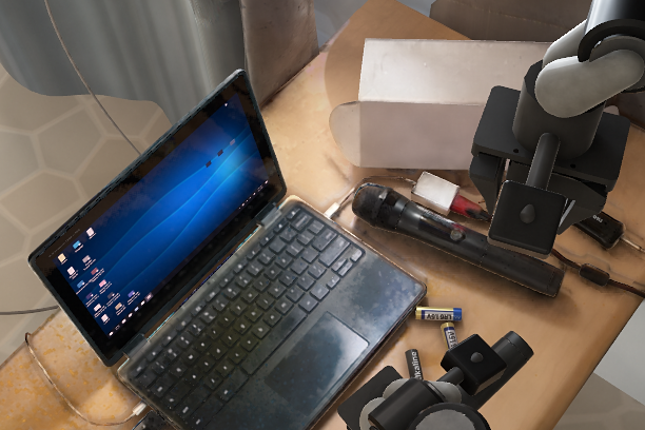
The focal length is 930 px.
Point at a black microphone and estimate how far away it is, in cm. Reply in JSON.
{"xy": [413, 219], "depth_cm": 106.0}
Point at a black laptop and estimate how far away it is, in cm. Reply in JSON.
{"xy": [305, 341], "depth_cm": 102.3}
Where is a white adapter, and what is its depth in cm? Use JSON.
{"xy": [433, 191], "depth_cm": 110.4}
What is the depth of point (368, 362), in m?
1.007
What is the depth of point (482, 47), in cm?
111.8
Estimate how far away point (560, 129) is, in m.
0.627
